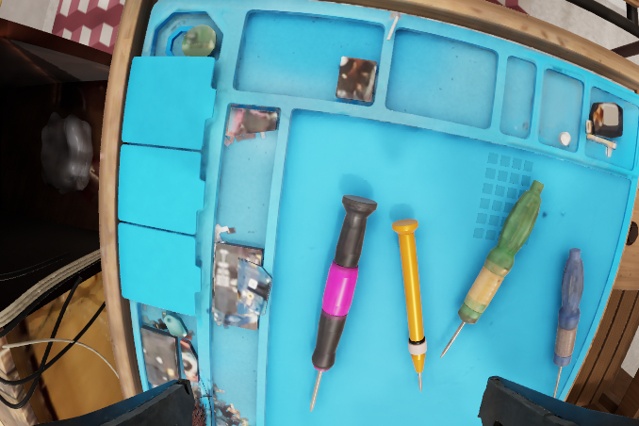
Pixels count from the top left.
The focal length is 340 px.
Aligning the TCP with the spot at pixel (518, 345) requires a shift to the right.
The axial distance from the jaws to the spot at pixel (321, 219) is 10.0 cm.
The TCP must translate sideways to align with the spot at pixel (321, 219), by 0.7 cm left.
